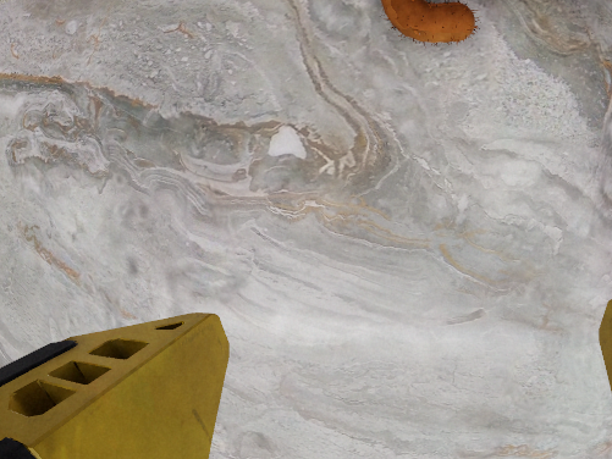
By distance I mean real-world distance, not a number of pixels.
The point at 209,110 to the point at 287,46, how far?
roughly 0.059 m

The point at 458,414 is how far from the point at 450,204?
roughly 0.146 m

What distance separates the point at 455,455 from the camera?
roughly 0.272 m

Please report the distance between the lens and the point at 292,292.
roughly 0.261 m

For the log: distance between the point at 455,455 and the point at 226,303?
roughly 0.194 m

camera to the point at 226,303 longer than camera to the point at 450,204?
yes

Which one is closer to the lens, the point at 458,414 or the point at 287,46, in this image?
the point at 287,46

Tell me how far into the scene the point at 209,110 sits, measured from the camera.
roughly 0.245 m

